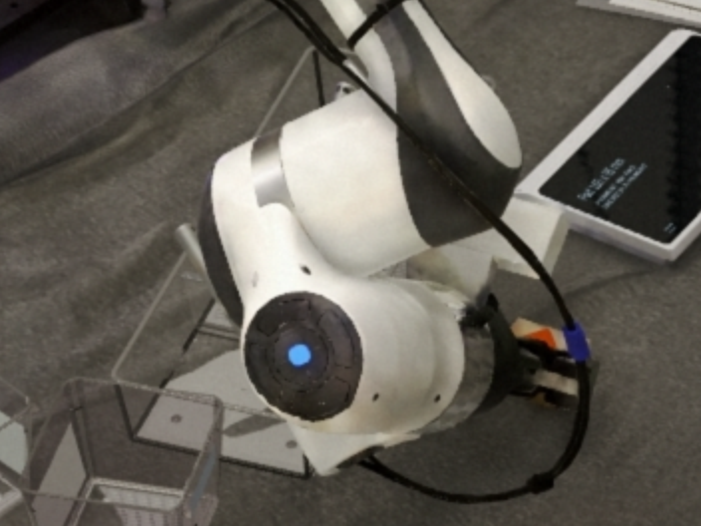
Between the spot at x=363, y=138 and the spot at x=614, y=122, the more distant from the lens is the spot at x=614, y=122.
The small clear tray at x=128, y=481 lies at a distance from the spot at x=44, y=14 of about 0.46 meters.
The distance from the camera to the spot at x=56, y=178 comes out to 3.04 meters.
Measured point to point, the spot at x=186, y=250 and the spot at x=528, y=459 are 0.25 meters apart.
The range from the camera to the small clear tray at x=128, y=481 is 2.81 meters.
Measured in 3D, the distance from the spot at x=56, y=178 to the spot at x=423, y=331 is 0.52 meters.
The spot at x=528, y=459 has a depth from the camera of 2.81 meters.
